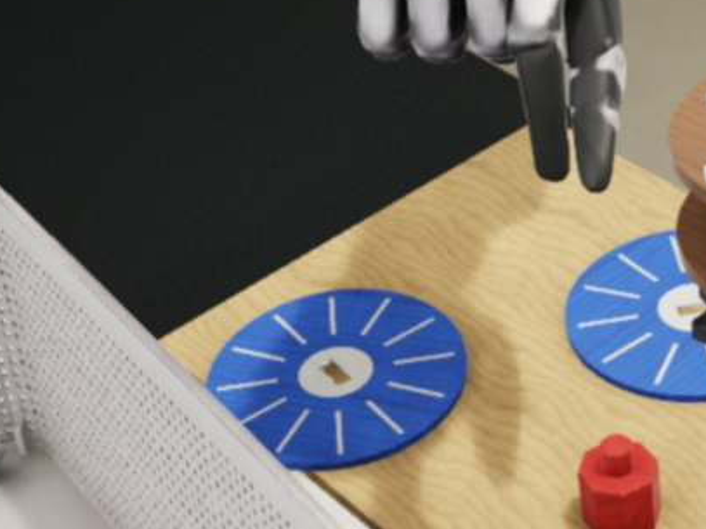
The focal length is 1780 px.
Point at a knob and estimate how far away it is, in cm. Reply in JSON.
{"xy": [627, 486], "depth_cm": 65.4}
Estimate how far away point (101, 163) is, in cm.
228.1
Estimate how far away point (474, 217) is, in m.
0.833
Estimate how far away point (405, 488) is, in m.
0.703
